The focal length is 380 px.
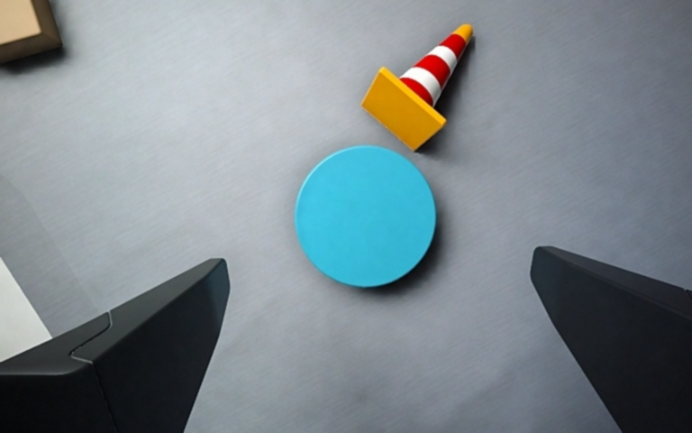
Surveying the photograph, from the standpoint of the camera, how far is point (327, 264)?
0.14 metres

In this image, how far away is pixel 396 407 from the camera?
15.8cm

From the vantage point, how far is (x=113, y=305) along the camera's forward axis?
0.501 feet

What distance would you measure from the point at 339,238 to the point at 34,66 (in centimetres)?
13.4

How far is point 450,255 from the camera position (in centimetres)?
15.5

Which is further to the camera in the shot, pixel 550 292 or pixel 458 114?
pixel 458 114

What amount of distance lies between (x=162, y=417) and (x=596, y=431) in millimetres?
172

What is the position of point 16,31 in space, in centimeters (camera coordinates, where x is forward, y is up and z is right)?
(13.5, 6.5, -11.5)

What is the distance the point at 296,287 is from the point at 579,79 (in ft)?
0.46

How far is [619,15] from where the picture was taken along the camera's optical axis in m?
0.15

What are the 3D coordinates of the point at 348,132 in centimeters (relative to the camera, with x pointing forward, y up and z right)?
(15.1, 3.3, 0.1)

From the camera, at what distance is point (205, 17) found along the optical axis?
0.15 metres

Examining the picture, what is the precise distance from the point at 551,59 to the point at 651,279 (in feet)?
0.35

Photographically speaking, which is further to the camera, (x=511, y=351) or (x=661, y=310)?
(x=511, y=351)

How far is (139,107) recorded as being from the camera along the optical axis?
149mm

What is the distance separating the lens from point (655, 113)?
154mm
